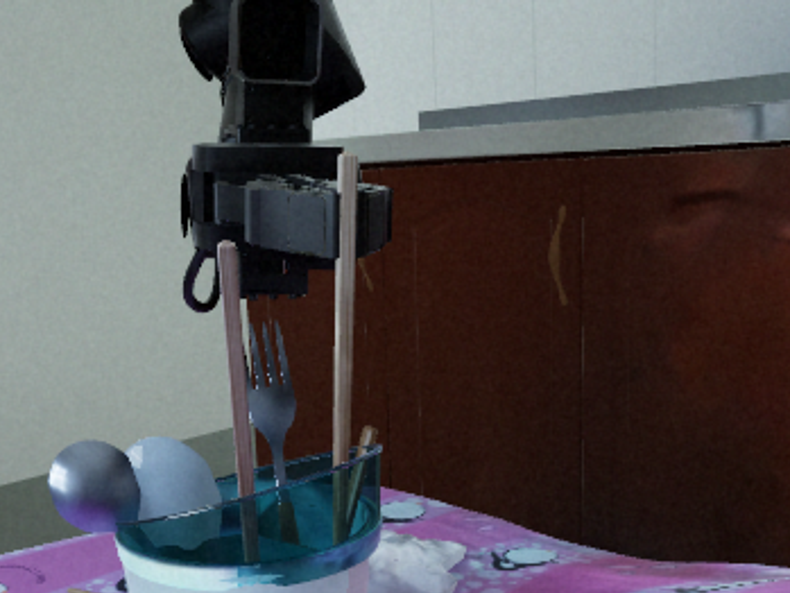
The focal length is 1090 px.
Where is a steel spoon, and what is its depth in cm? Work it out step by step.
Position in the image: (84, 471)
Edge pixels: (78, 441), (108, 531)
Span in pixels = √((108 - 78)² + (531 - 441)²) = 95 px
Real span ≈ 4.3 cm
Distance from the camera = focal length × real span / span in pixels = 1090 × 4.3 / 95 = 49.3 cm
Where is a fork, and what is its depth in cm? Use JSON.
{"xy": [270, 401], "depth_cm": 56.5}
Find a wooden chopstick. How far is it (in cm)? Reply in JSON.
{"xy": [342, 302], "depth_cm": 46.6}
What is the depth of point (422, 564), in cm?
70.8
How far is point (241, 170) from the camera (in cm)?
57.3
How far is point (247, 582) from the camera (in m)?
0.46
